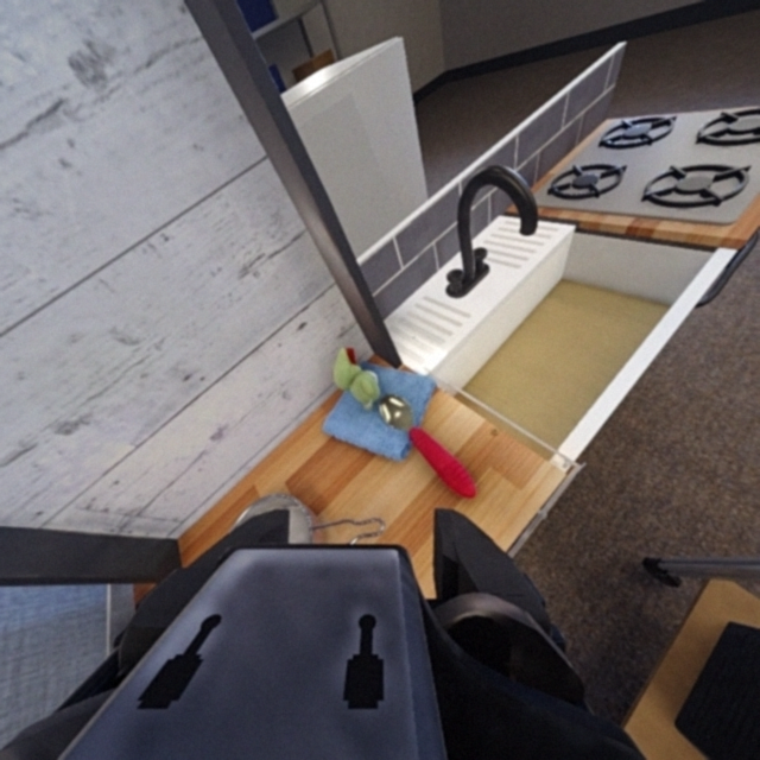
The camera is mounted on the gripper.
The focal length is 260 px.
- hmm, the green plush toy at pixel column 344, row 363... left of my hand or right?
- left
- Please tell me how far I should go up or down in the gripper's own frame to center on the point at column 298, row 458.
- 3.6 cm down
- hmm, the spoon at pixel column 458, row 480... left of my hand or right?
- right
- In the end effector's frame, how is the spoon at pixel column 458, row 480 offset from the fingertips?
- 7.7 cm right, 3.0 cm down, 12.5 cm forward
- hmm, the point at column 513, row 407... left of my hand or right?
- right
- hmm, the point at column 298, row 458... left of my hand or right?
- left
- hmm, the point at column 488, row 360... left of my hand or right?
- right
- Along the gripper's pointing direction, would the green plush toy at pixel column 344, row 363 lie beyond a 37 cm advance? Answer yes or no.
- no
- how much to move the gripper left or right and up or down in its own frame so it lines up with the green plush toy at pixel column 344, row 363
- 3.1 cm left, 7.5 cm up
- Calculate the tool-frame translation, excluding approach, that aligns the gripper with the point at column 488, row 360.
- 18.0 cm right, 8.7 cm up
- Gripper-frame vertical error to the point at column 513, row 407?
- 1.8 cm up
